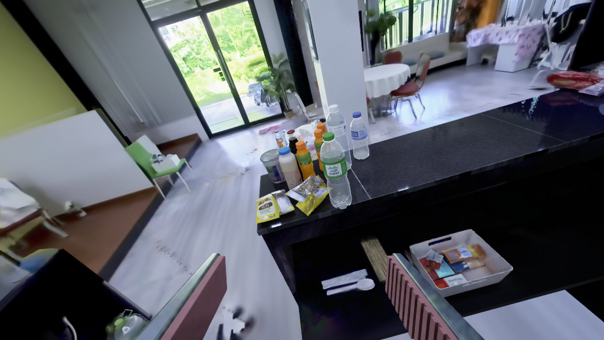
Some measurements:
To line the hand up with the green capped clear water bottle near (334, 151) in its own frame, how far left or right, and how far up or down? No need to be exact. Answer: 8 cm right / 3 cm up
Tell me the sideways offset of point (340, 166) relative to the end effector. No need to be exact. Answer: 10 cm right
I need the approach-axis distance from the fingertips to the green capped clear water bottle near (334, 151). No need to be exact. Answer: 42 cm
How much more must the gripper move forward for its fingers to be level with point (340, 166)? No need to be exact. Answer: 43 cm
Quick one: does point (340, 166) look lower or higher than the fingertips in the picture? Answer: higher
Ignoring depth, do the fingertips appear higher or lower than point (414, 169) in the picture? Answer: lower
